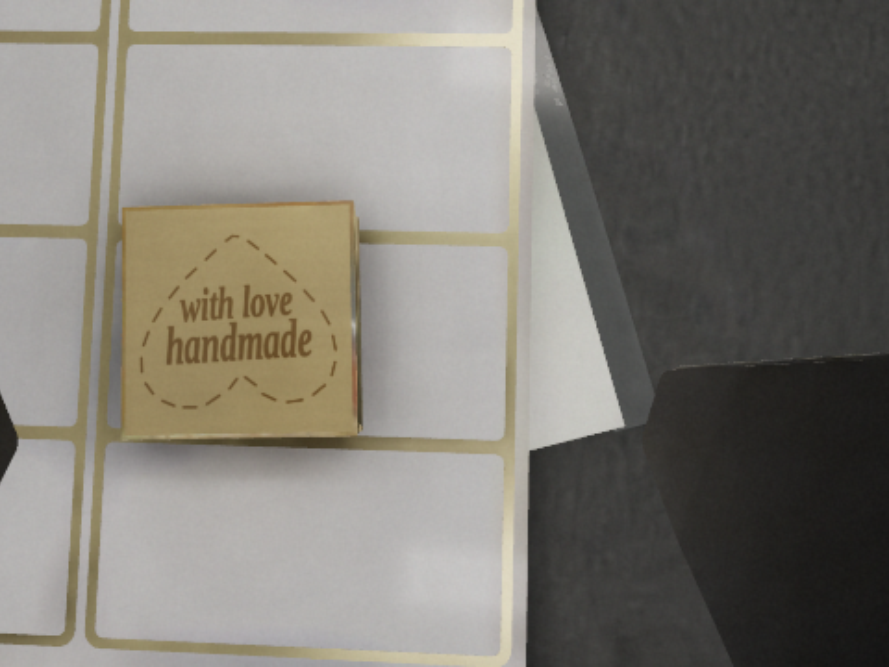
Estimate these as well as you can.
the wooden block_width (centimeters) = 5.2
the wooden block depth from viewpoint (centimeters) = 16.4
